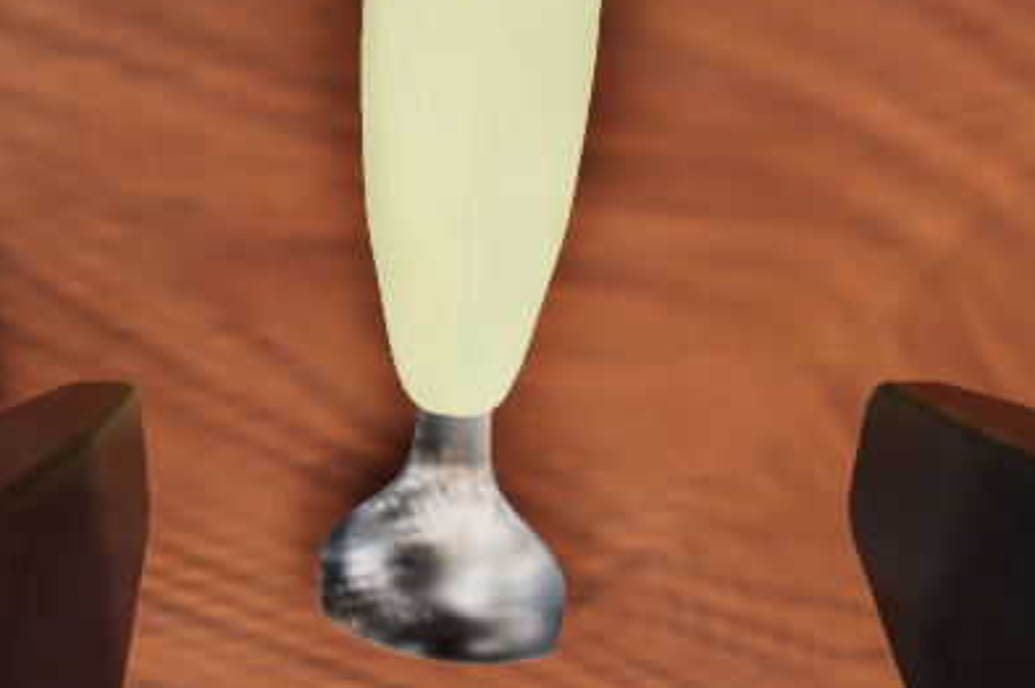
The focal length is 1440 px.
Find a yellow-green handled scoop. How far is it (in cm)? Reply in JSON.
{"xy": [474, 185], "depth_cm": 13.3}
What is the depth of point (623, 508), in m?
0.183
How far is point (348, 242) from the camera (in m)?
0.158
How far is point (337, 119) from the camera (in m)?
0.148
